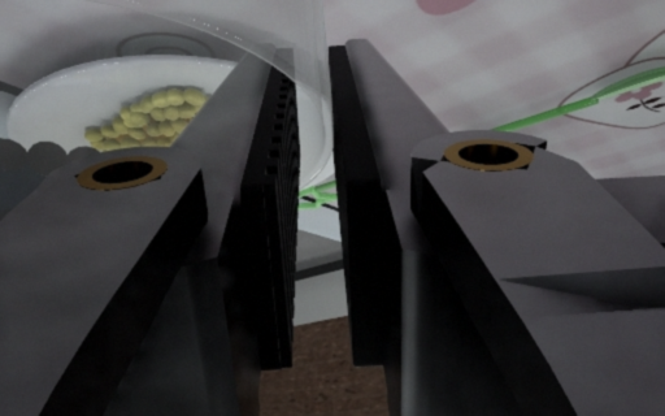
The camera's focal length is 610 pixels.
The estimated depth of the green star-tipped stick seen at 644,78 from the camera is 26 cm.
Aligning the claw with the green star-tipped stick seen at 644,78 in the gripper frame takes 14 cm to the right and 3 cm down.
